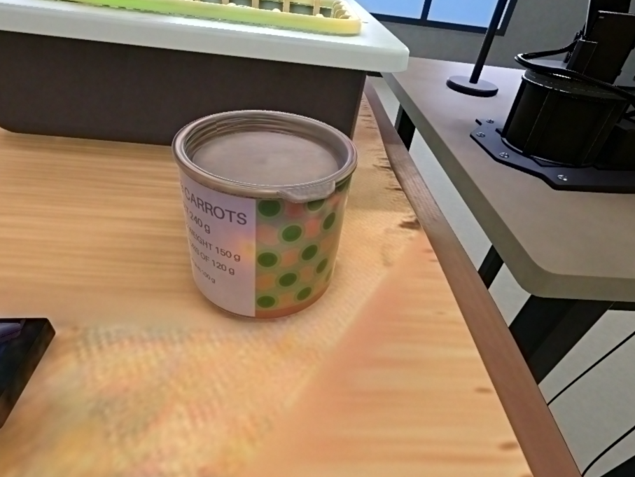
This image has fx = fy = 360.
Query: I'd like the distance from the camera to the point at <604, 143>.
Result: 33.2 centimetres
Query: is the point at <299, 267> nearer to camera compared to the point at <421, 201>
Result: yes
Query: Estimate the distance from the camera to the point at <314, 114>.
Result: 22.4 centimetres
